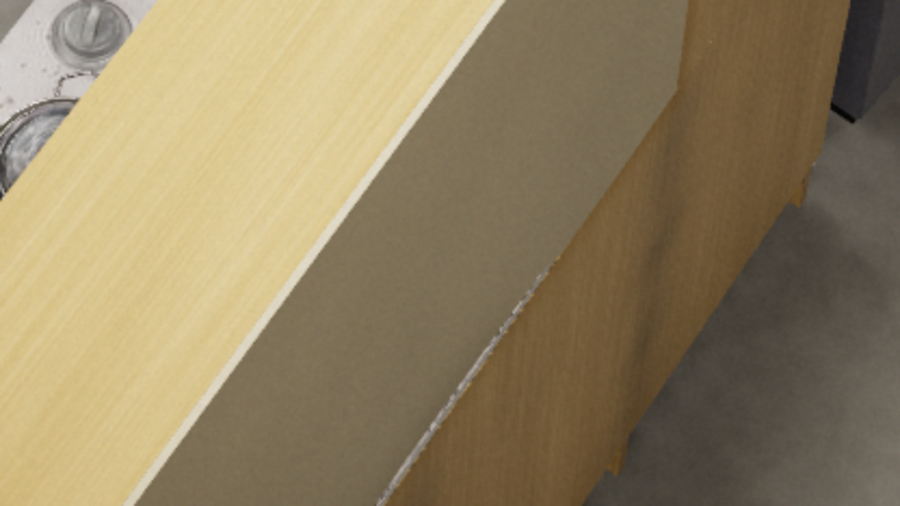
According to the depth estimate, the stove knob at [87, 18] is 10.1 ft from the camera.
